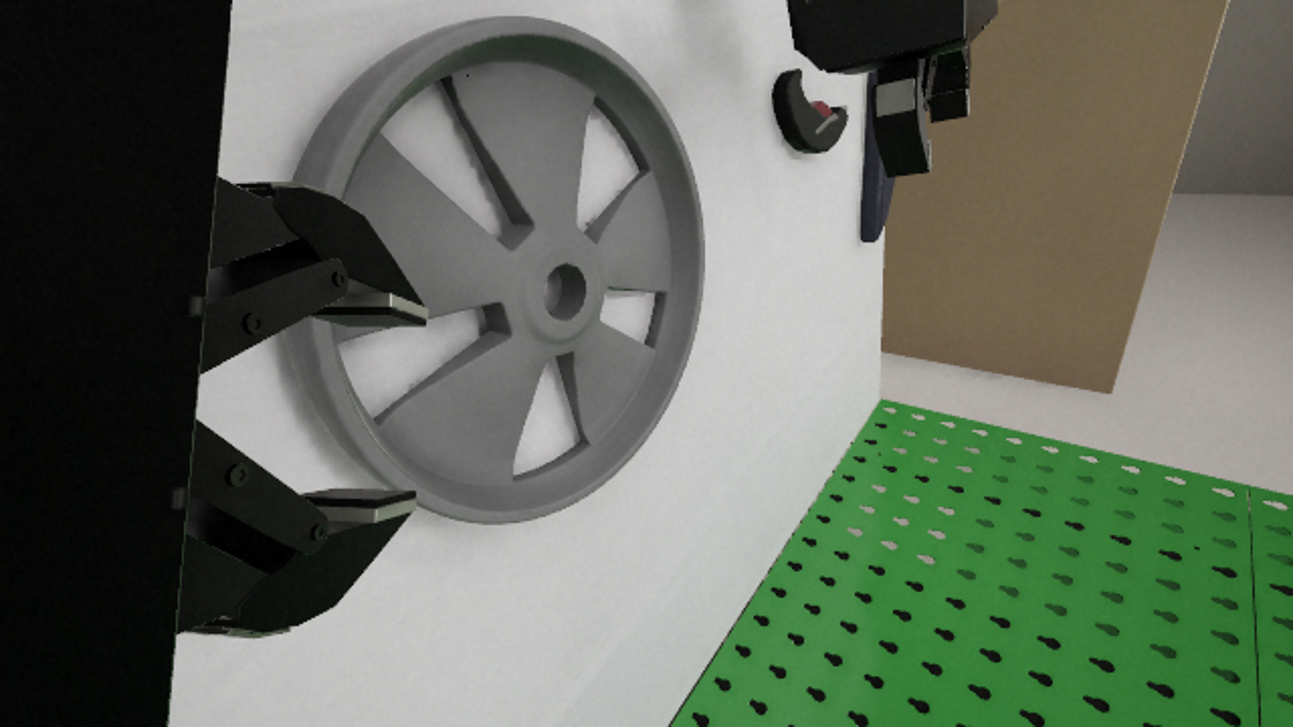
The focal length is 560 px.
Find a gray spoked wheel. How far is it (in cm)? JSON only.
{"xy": [615, 390], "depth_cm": 42.0}
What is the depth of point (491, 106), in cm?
29.8
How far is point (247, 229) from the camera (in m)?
0.098
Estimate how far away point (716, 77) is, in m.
0.466
